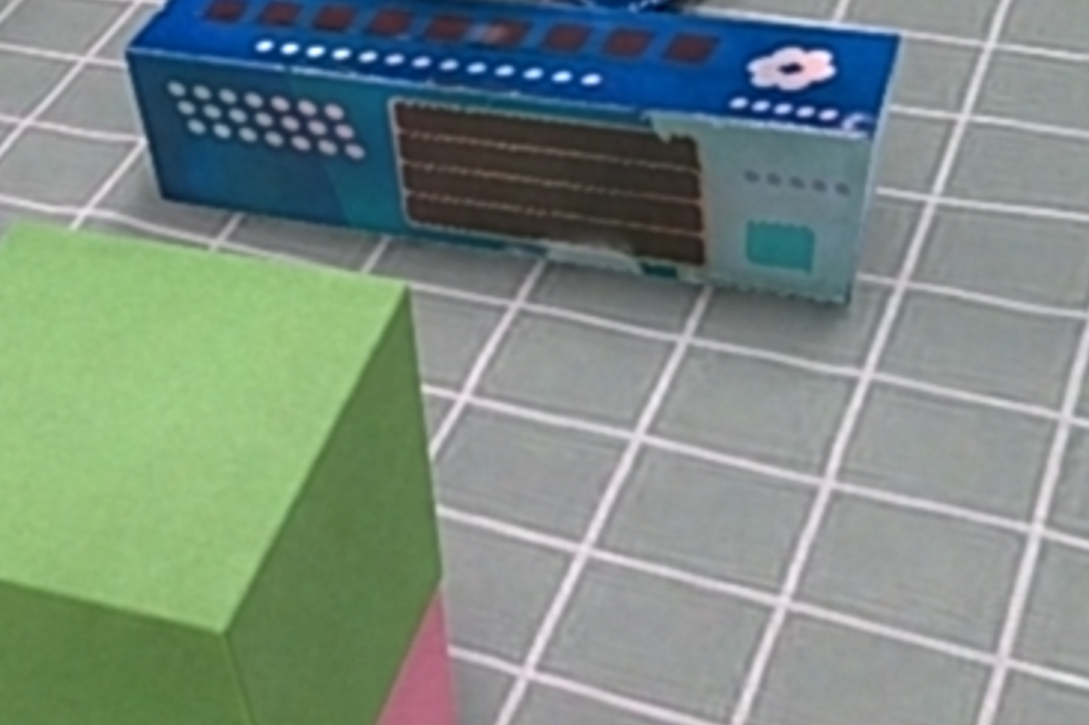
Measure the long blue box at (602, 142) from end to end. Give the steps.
True span: about 20.9 cm
Endpoints: (137, 99), (880, 169)
Span in pixels = sqrt((880 - 137)^2 + (169 - 99)^2) = 746 px
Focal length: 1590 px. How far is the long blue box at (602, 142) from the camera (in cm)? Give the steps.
Distance = focal length * true span / span in pixels = 1590 * 20.9 / 746 = 44.5 cm
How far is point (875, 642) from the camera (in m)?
0.357
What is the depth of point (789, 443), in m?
0.397
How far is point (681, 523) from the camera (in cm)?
38.6
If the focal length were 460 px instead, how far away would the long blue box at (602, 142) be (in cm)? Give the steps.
Distance = focal length * true span / span in pixels = 460 * 20.9 / 746 = 12.9 cm
